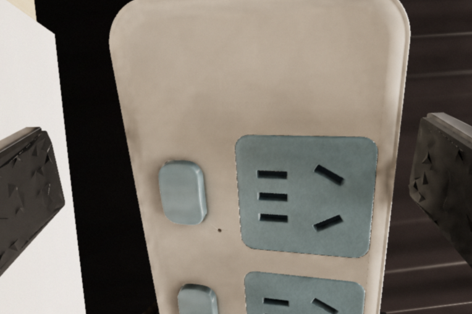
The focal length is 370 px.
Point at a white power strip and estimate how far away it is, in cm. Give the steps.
Pixel: (242, 213)
Opposite edges: (130, 158), (396, 158)
Size in the image = 396 - 130 = 266 px
True size ≈ 6.8 cm
Depth = focal length * true size / size in the image = 370 * 6.8 / 266 = 9.5 cm
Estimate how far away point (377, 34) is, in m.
0.07
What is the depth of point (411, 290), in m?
1.53
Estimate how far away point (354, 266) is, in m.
0.10
